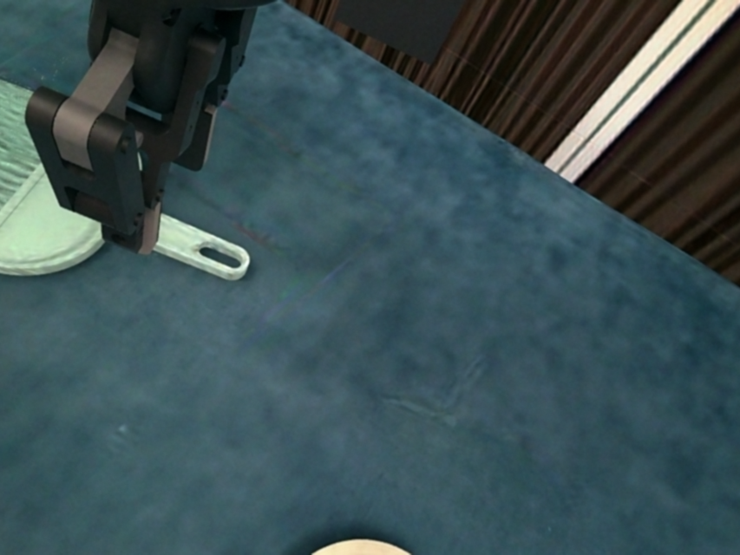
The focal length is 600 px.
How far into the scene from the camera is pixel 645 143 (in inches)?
28.75

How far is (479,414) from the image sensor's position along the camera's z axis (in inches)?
14.17

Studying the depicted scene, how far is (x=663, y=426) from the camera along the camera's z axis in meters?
0.404

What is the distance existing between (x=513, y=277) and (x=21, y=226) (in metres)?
0.312

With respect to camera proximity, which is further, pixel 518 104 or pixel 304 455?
pixel 518 104

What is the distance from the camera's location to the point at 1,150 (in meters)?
0.336

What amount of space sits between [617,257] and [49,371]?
407mm

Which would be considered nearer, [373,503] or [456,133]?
[373,503]

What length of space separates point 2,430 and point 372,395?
0.184 meters

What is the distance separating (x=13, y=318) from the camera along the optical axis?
293 mm

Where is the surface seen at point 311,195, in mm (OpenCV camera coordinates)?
(-40, -56, 406)

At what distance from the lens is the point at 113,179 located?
167mm

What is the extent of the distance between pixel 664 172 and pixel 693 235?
0.083 meters

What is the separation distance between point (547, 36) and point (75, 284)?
2.084 ft

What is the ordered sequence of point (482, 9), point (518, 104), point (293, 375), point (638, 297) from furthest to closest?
point (518, 104) > point (482, 9) > point (638, 297) > point (293, 375)

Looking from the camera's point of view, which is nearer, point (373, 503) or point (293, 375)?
point (373, 503)

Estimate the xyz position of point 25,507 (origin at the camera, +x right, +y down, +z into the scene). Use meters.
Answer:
(-0.148, 0.099, 0.252)

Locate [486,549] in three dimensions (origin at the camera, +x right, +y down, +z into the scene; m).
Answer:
(0.061, 0.143, 0.316)

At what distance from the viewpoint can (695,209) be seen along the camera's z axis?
0.717 metres

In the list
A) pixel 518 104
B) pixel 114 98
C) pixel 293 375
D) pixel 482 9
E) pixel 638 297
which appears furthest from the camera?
pixel 518 104

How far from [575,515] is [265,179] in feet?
0.919

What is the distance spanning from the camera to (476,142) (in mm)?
503

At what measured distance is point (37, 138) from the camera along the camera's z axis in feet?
0.522
